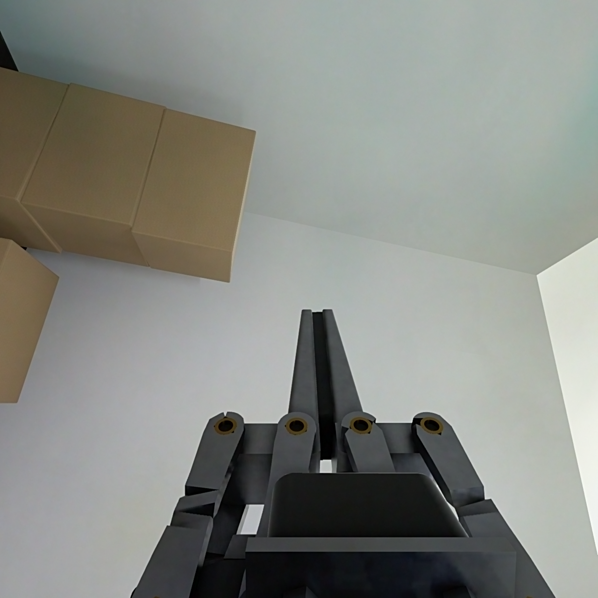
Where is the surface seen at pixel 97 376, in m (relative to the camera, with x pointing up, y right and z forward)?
(-0.362, -0.937, 1.753)

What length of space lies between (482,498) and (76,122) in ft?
5.86

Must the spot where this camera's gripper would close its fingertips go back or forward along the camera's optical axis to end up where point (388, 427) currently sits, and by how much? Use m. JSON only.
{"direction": "back", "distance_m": 0.063}

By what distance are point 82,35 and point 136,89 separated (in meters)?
0.25

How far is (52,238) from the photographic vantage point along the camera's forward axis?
1.58 m

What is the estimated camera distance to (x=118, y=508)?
1.56 metres

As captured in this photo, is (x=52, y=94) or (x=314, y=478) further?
(x=52, y=94)

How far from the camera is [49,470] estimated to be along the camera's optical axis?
1562mm

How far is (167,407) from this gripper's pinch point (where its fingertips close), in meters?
1.78

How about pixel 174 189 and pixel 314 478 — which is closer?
pixel 314 478

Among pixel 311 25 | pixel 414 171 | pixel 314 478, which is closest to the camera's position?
pixel 314 478

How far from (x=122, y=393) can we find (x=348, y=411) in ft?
6.16

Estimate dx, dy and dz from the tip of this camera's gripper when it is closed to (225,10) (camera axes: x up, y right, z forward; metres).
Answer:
(1.045, -0.271, 1.174)

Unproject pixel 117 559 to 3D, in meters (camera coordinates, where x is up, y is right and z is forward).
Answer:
(-1.028, -0.719, 1.489)

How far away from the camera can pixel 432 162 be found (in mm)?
1860

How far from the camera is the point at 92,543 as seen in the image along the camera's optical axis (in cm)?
149.3

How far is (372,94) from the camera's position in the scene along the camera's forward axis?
5.170 ft

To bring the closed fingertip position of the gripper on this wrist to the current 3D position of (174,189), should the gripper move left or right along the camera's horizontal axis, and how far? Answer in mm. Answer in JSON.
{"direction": "left", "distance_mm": 490}

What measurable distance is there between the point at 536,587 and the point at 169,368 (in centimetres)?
191.5

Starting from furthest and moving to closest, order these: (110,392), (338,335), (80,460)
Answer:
(110,392) → (80,460) → (338,335)

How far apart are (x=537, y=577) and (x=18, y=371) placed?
1880mm

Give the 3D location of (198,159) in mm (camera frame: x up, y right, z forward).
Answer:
(559, -400, 1506)

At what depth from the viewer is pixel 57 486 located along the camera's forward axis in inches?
60.84

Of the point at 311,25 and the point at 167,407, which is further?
the point at 167,407

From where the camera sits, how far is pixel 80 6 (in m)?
1.38

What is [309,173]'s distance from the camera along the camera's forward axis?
2002 millimetres

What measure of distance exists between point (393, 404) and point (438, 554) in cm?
210.7
